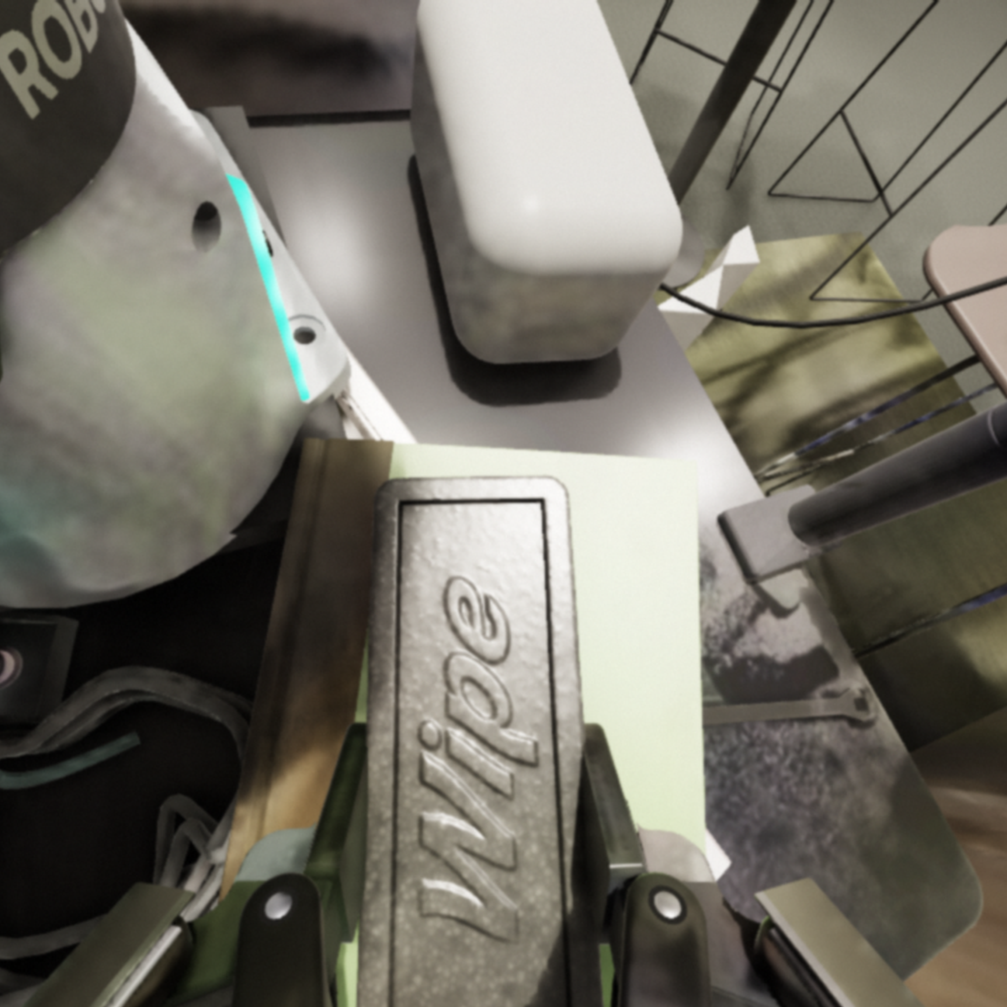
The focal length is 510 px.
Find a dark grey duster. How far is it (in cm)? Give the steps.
Pixel: (468, 943)
Edge pixels: (367, 776), (582, 776)
Apparent size = 582 - 367 = 215 px
Actual size: about 4.7 cm
Distance = focal length * actual size / apparent size = 510 * 4.7 / 215 = 11.1 cm
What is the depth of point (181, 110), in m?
0.12
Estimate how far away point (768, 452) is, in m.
1.40
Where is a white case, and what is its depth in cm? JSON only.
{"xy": [511, 146], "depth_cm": 21.3}
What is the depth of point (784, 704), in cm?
25.9
